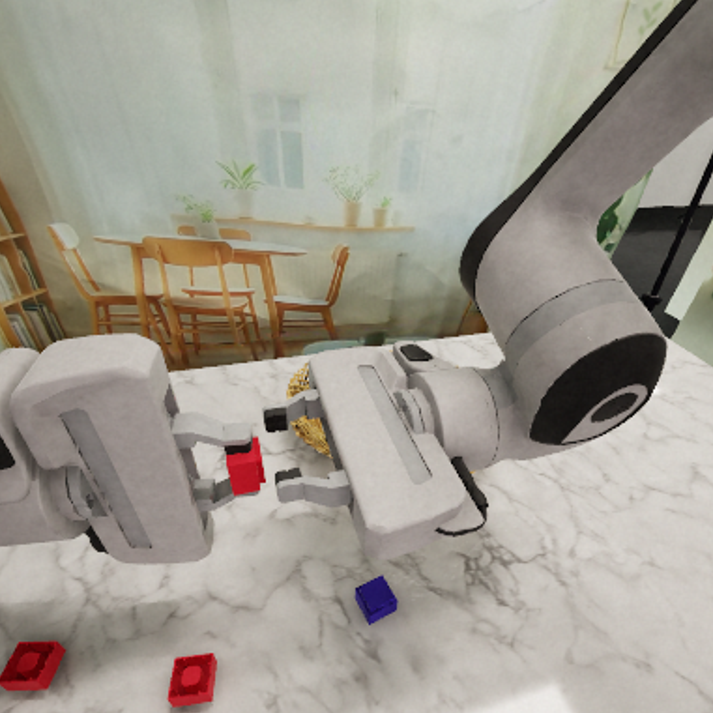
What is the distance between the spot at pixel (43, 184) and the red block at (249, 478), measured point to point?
33.7 in.

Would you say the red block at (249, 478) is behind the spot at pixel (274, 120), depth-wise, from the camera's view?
No.

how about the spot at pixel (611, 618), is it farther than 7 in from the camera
Yes.

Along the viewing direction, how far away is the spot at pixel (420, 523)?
10.0 in.

